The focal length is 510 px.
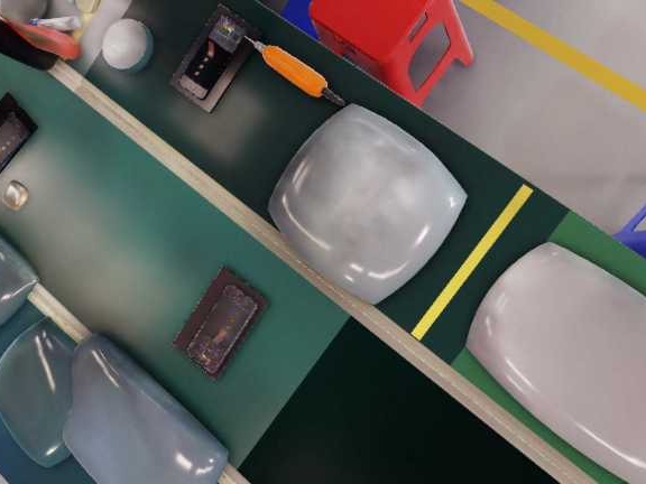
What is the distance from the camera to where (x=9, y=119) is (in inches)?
47.76

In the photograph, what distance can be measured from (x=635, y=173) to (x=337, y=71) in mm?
1051

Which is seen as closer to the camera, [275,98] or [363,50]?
[275,98]

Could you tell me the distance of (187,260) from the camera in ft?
3.516

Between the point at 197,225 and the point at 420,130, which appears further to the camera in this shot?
the point at 197,225

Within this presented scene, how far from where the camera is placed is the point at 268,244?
101.5 centimetres

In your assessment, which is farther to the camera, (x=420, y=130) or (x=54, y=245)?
(x=54, y=245)

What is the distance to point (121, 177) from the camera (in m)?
1.130

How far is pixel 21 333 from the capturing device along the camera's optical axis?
1188 mm

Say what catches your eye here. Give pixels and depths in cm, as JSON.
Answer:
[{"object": "translucent rounded slab", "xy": [36, 363], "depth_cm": 111.3}]

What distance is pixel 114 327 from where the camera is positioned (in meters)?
1.117

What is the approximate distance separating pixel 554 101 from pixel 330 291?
3.533 ft

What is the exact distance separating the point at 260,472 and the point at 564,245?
2.341 ft

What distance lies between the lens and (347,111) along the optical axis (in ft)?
3.137

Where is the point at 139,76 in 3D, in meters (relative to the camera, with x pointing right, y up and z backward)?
(-0.394, 0.358, -1.128)

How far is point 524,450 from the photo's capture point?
2.795 ft

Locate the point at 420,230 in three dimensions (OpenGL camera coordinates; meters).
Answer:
(0.171, 0.021, -0.881)

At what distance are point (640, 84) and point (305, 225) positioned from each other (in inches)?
48.29
